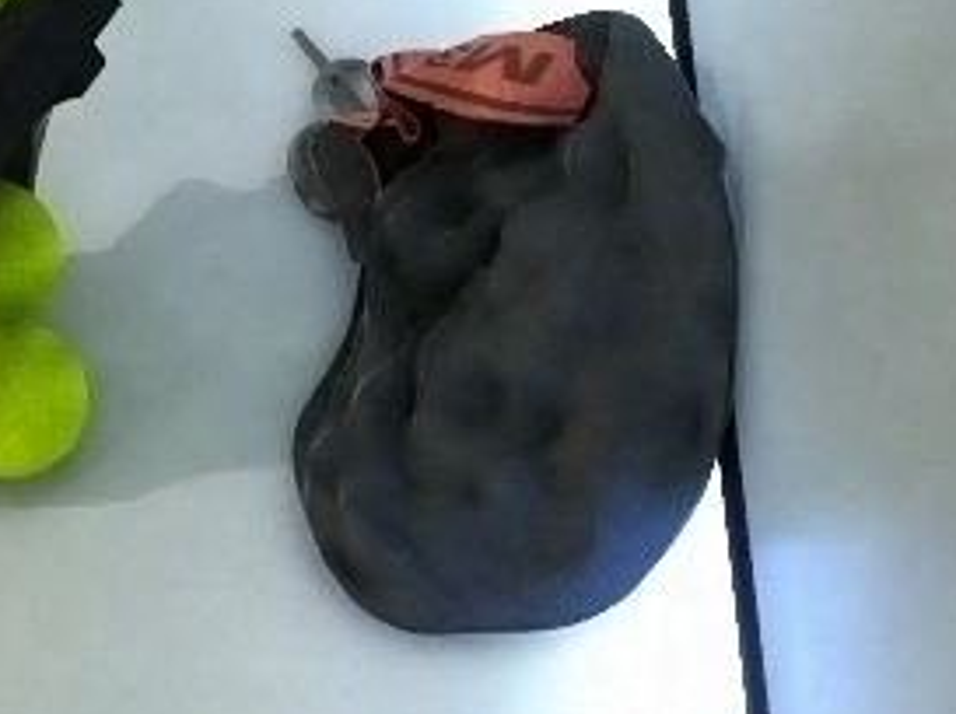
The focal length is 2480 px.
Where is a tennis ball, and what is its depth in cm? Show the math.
Position in the image: (29, 376)
Opposite edges: (8, 319), (8, 475)
Span in pixels = 475 - 319 = 156 px
Physical span ≈ 6.3 cm
Depth = focal length * physical span / span in pixels = 2480 * 6.3 / 156 = 100.2 cm
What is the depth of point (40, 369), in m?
0.998
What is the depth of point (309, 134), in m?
1.152
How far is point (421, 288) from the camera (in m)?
1.073
